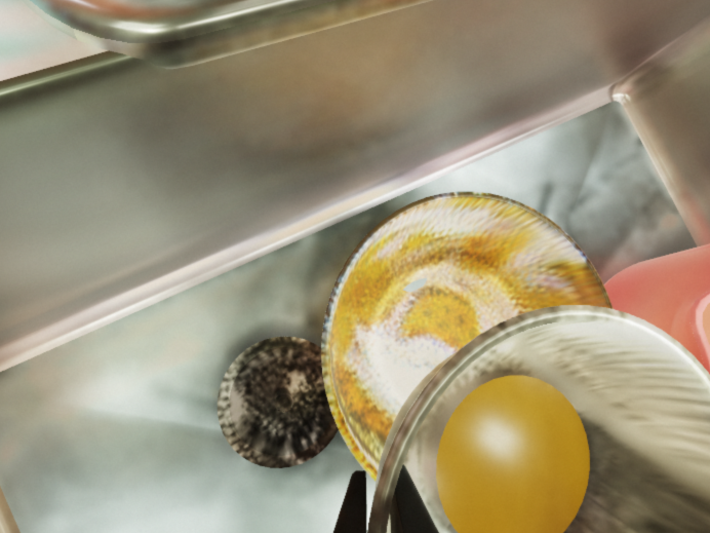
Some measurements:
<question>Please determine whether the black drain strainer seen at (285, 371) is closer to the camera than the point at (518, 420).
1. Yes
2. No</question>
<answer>2. No</answer>
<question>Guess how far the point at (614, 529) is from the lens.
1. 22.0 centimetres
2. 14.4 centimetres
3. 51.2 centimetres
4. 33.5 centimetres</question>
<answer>2. 14.4 centimetres</answer>
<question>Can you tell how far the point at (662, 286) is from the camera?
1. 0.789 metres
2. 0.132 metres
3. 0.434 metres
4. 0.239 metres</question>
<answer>4. 0.239 metres</answer>
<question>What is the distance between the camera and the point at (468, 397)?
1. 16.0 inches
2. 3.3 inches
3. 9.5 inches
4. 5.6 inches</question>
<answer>4. 5.6 inches</answer>
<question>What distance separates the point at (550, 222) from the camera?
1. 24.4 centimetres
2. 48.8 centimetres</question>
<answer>1. 24.4 centimetres</answer>
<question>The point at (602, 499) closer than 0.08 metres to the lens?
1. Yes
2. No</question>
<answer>2. No</answer>
